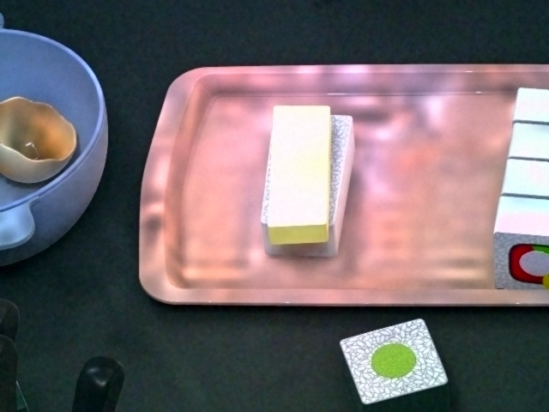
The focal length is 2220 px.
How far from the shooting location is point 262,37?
1.093 metres

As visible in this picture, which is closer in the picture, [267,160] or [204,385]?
[204,385]

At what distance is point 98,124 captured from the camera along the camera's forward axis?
0.977 metres

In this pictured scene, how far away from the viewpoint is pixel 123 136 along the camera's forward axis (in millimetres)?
1052

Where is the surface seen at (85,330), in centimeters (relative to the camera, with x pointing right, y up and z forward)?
(-8.3, -5.4, 96.9)

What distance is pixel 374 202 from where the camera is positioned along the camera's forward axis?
3.300 ft

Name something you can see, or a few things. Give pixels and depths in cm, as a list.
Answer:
- black knife handle (91,383): 72.6 cm
- yellow block (305,209): 95.9 cm

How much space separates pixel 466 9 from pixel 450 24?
0.51 inches

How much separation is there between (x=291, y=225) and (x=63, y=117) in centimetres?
14.4

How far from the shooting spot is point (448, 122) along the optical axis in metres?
1.038

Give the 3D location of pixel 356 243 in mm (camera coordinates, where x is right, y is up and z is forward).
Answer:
(37, -17, 990)

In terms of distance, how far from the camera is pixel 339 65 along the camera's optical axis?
1.056m

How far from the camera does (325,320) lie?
3.157 ft

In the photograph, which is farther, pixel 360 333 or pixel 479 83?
pixel 479 83

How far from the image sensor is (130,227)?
101.0 centimetres

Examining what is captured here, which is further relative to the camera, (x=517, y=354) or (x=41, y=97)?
(x=41, y=97)

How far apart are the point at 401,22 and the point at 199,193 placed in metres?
0.148
